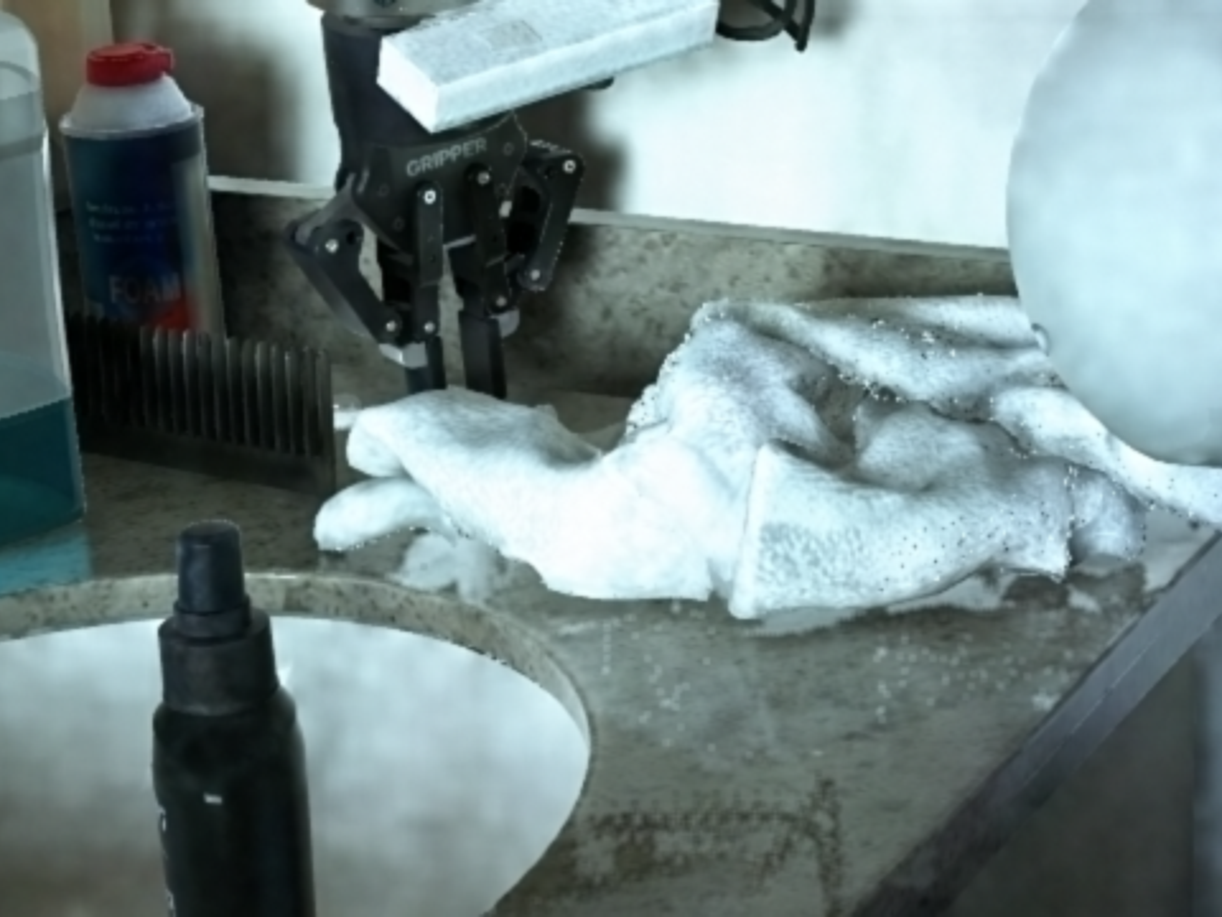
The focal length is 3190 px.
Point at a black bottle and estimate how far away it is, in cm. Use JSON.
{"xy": [243, 821], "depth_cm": 74.3}
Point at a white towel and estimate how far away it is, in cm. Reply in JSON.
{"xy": [846, 482], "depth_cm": 111.9}
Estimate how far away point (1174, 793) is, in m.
1.288
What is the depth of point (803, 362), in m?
1.167
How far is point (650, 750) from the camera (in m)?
1.038
